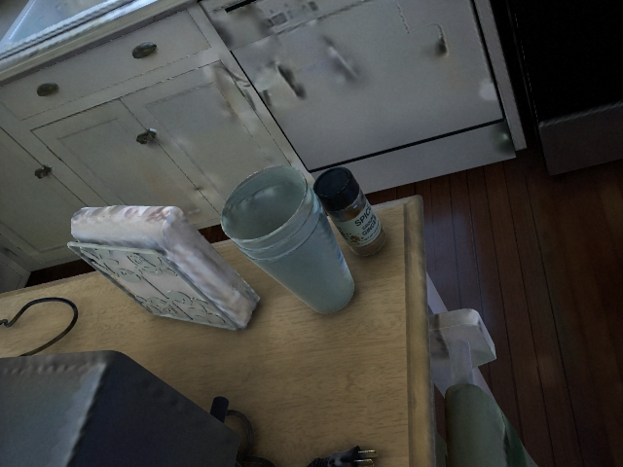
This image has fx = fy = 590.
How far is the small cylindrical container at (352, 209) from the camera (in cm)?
63.4
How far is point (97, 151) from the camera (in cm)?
192.9
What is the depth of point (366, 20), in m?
1.46
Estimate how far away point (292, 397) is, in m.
0.59
